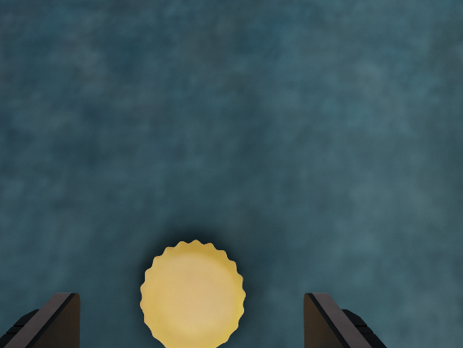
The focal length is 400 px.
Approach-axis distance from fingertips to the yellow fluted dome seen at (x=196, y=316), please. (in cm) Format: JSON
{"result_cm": 3.1}
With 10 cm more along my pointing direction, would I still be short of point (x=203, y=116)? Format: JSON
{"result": false}
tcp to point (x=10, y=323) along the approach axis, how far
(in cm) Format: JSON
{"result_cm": 5.1}
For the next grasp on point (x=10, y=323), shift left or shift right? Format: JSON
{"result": "left"}
